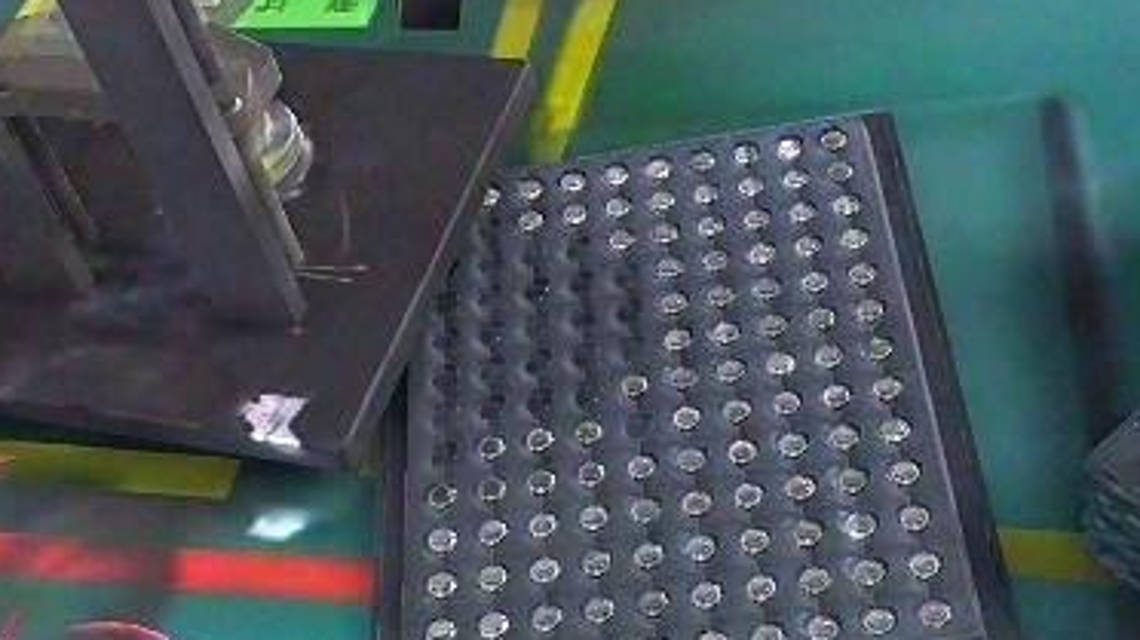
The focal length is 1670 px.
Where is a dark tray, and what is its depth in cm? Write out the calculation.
Location: (638, 552)
Endpoints: (377, 476), (963, 398)
Span in pixels = √((963 − 377)² + (476 − 398)²) = 591 px
True span ≈ 21.9 cm
Depth = focal length × true span ÷ span in pixels = 1670 × 21.9 ÷ 591 = 61.9 cm
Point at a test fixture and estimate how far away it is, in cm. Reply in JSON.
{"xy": [231, 234], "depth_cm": 61.2}
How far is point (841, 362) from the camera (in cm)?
61.5
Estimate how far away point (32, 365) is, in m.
0.656
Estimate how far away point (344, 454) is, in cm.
60.7
